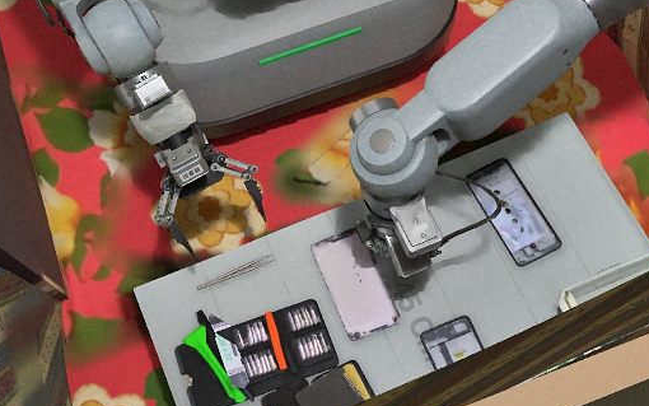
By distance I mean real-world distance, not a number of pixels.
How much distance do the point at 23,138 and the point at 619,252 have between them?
3.169 feet

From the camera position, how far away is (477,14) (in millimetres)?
1598

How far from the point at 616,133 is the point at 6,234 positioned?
98.6 cm

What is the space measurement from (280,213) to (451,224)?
1.067ft

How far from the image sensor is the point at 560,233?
126.6 cm

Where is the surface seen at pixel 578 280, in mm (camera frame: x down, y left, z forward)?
(107, -350, 1237)

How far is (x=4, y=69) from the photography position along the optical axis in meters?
1.553

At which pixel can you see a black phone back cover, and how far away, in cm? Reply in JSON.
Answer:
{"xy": [279, 404], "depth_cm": 118.8}

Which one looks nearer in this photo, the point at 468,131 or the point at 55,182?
the point at 468,131

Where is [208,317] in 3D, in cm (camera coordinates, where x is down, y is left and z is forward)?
(15.8, 16.1, 124.6)

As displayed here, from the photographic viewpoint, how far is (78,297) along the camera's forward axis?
1445 mm

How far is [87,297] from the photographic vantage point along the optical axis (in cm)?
144.5

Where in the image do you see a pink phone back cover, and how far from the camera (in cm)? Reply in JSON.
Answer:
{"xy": [360, 316], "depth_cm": 123.1}

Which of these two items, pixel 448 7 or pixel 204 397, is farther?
pixel 448 7

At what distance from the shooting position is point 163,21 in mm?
1295

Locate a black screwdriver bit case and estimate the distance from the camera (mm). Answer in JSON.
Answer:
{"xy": [309, 353], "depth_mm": 1208}

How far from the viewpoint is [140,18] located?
109.6 centimetres

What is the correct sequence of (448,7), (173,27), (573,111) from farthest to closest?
(573,111) → (448,7) → (173,27)

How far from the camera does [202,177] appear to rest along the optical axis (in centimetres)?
115.7

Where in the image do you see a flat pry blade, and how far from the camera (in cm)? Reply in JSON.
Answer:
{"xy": [234, 364], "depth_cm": 120.8}

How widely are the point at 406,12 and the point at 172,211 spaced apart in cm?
46.9
